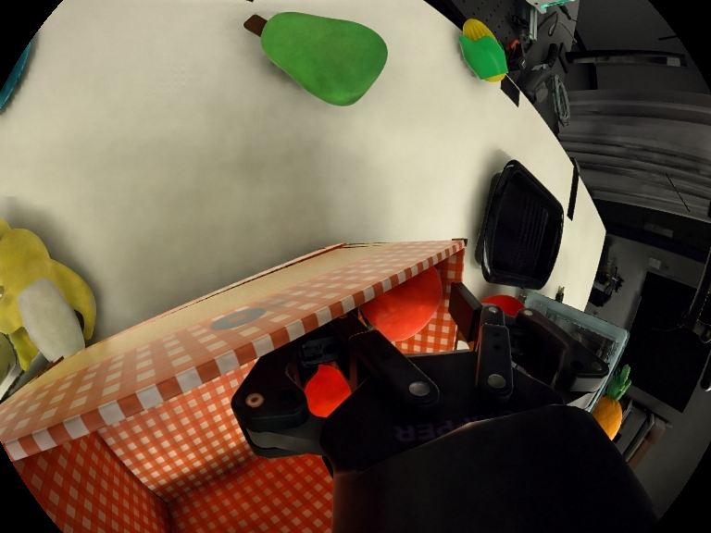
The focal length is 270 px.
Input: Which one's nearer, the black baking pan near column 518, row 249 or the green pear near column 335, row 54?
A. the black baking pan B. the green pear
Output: B
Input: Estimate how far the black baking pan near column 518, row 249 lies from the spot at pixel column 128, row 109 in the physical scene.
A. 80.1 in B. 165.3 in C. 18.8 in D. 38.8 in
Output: C
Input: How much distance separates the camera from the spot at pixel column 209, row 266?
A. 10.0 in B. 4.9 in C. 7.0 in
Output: C
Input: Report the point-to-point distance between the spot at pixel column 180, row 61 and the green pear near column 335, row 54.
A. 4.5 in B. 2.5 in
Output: A
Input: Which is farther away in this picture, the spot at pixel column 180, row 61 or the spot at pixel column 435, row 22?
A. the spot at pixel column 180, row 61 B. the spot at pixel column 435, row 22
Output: B
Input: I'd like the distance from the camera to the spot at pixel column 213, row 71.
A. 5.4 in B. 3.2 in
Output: A
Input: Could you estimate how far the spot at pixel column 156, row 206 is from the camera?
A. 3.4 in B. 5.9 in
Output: B
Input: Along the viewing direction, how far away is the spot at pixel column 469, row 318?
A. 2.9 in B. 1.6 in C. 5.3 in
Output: C
